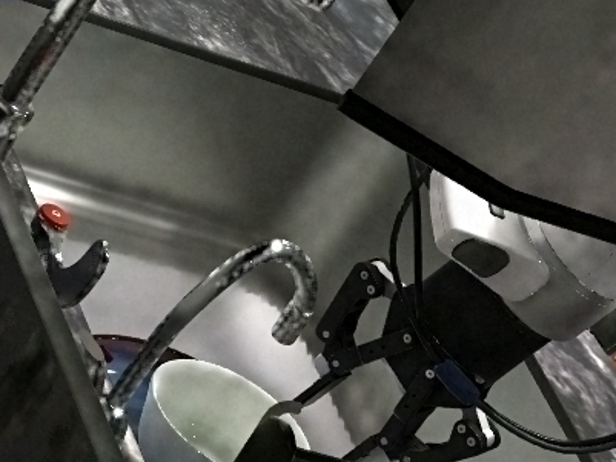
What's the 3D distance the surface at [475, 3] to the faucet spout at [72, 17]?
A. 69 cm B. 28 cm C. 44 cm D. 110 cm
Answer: C
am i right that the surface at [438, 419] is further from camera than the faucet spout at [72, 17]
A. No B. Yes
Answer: B
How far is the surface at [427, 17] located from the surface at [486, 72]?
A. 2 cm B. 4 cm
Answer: B
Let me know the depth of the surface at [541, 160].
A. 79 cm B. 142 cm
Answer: B
